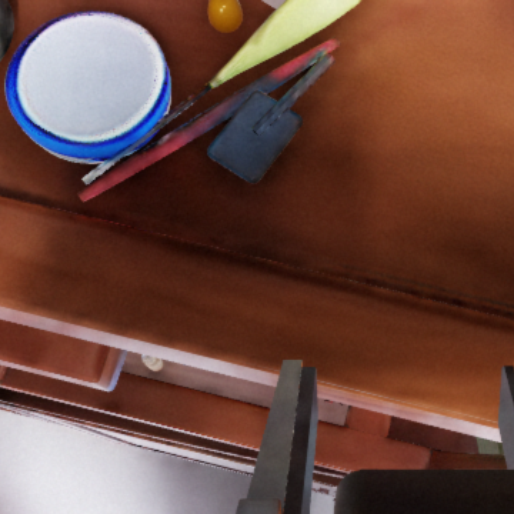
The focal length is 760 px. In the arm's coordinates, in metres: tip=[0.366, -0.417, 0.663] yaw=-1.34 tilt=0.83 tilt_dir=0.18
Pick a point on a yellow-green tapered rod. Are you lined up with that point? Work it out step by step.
Yellow-green tapered rod: pixel (270, 36)
Going straight down, the gripper lands at: (339, 487)
Gap right in the image ≈ -0.036 m
Gap up in the image ≈ 0.112 m
Image right, in the arm's axes = (cos(yaw), sin(yaw)) = (cos(-1.34), sin(-1.34)) = (0.229, -0.973)
Image up, in the arm's axes = (-sin(yaw), cos(yaw)) = (0.973, 0.229)
Move = gap right × image right + gap up × image up = -0.036 × (0.229, -0.973) + 0.112 × (0.973, 0.229) = (0.101, 0.061) m
Goal = tip + move = (0.366, -0.417) + (0.101, 0.061) = (0.467, -0.356) m
Distance to move = √(0.101² + 0.061²) = 0.118 m
Lined up (within 0.02 m)? 0.118 ≥ 0.02, so no
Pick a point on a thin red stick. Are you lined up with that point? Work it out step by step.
Thin red stick: pixel (192, 132)
Going straight down, the gripper lands at: (339, 487)
Gap right in the image ≈ -0.059 m
Gap up in the image ≈ 0.082 m
Image right, in the arm's axes = (cos(yaw), sin(yaw)) = (cos(-1.34), sin(-1.34)) = (0.229, -0.973)
Image up, in the arm's axes = (-sin(yaw), cos(yaw)) = (0.973, 0.229)
Move = gap right × image right + gap up × image up = -0.059 × (0.229, -0.973) + 0.082 × (0.973, 0.229) = (0.066, 0.076) m
Goal = tip + move = (0.366, -0.417) + (0.066, 0.076) = (0.432, -0.341) m
Distance to move = √(0.066² + 0.076²) = 0.101 m
Lined up (within 0.02 m)? 0.101 ≥ 0.02, so no
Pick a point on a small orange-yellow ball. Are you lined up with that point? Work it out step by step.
Small orange-yellow ball: pixel (222, 13)
Going straight down, the gripper lands at: (339, 487)
Gap right in the image ≈ -0.052 m
Gap up in the image ≈ 0.119 m
Image right, in the arm's axes = (cos(yaw), sin(yaw)) = (cos(-1.34), sin(-1.34)) = (0.229, -0.973)
Image up, in the arm's axes = (-sin(yaw), cos(yaw)) = (0.973, 0.229)
Move = gap right × image right + gap up × image up = -0.052 × (0.229, -0.973) + 0.119 × (0.973, 0.229) = (0.104, 0.078) m
Goal = tip + move = (0.366, -0.417) + (0.104, 0.078) = (0.470, -0.339) m
Distance to move = √(0.104² + 0.078²) = 0.130 m
Lined up (within 0.02 m)? 0.130 ≥ 0.02, so no
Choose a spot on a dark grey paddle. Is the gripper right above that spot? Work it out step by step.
Dark grey paddle: pixel (243, 144)
Going straight down, the gripper lands at: (339, 487)
Gap right in the image ≈ -0.044 m
Gap up in the image ≈ 0.077 m
Image right, in the arm's axes = (cos(yaw), sin(yaw)) = (cos(-1.34), sin(-1.34)) = (0.229, -0.973)
Image up, in the arm's axes = (-sin(yaw), cos(yaw)) = (0.973, 0.229)
Move = gap right × image right + gap up × image up = -0.044 × (0.229, -0.973) + 0.077 × (0.973, 0.229) = (0.065, 0.060) m
Goal = tip + move = (0.366, -0.417) + (0.065, 0.060) = (0.431, -0.357) m
Distance to move = √(0.065² + 0.060²) = 0.088 m
Lined up (within 0.02 m)? 0.088 ≥ 0.02, so no
